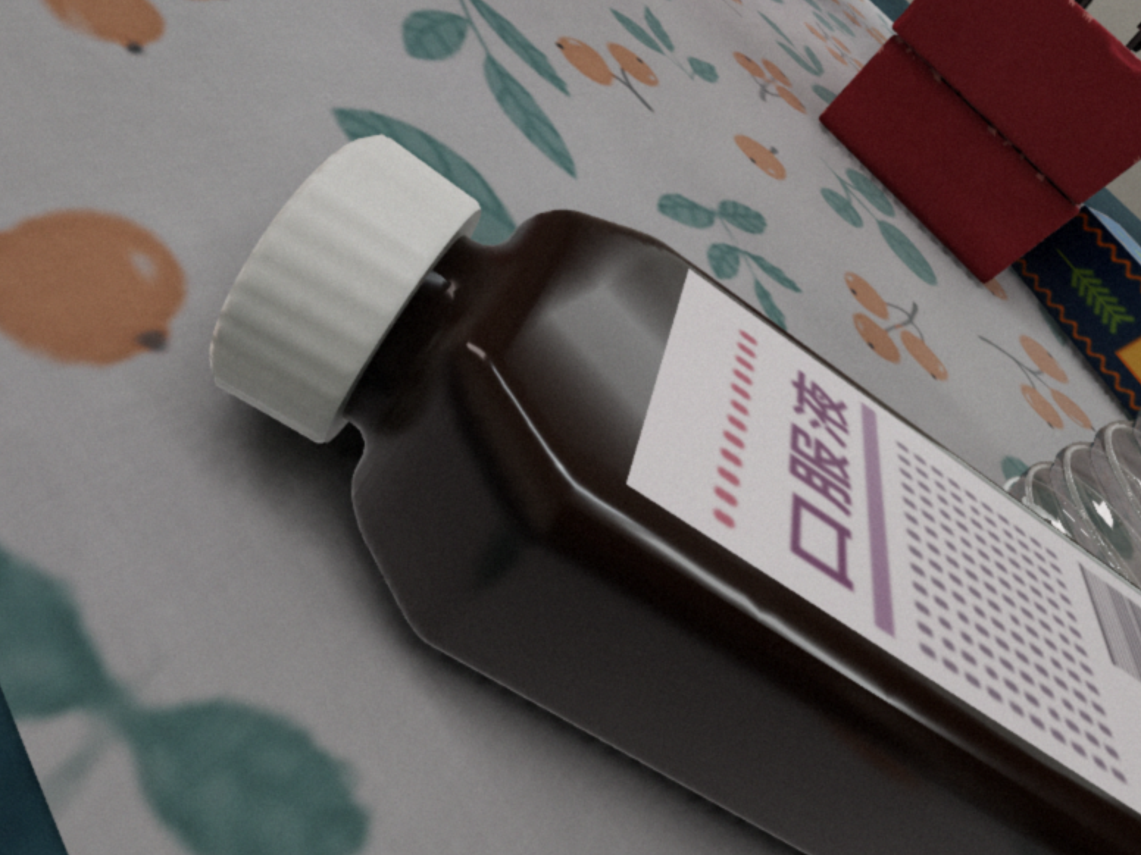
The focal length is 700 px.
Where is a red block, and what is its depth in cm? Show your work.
Position in the image: (947, 137)
Opposite edges: (852, 77), (1033, 246)
Apparent span = sqrt((1033 - 852)^2 + (246 - 77)^2) = 248 px
Actual span ≈ 11.4 cm
Depth = focal length * actual span / apparent span = 700 * 11.4 / 248 = 32.2 cm
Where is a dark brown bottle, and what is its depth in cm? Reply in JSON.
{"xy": [1066, 791], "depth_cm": 8.1}
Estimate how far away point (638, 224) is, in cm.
19.0
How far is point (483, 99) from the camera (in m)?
0.187
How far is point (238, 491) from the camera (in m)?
0.092
